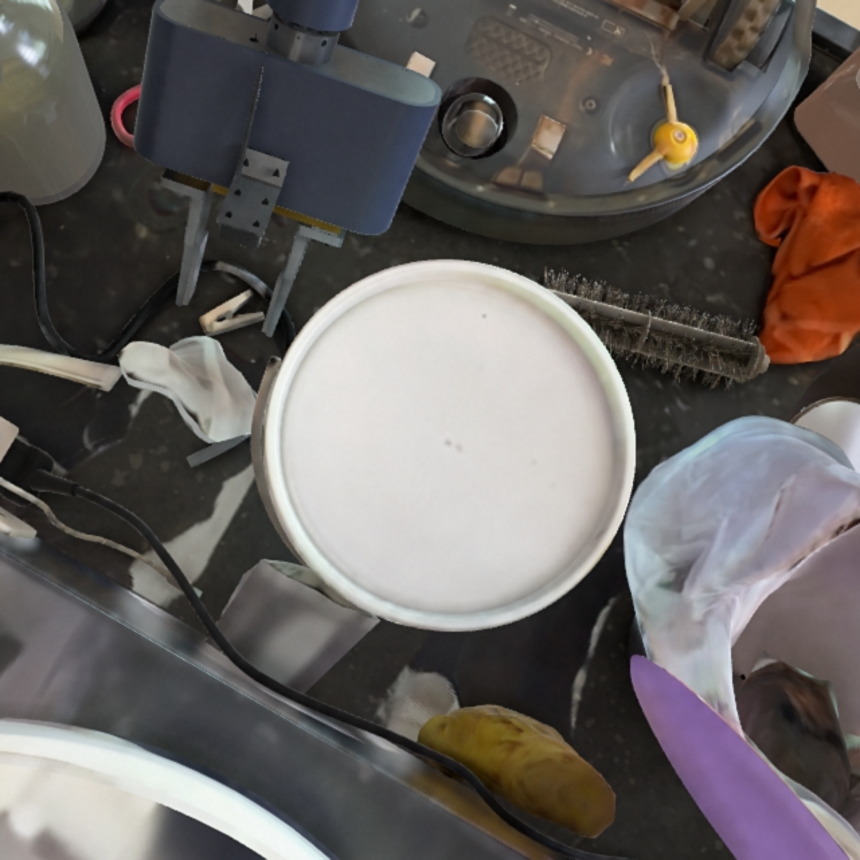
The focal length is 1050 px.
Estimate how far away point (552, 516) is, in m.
0.525
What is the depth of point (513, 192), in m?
0.648
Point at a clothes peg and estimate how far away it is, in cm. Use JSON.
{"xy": [212, 319], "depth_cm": 69.3}
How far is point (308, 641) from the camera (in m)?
0.563
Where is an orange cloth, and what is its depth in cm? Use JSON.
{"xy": [825, 308], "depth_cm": 69.4}
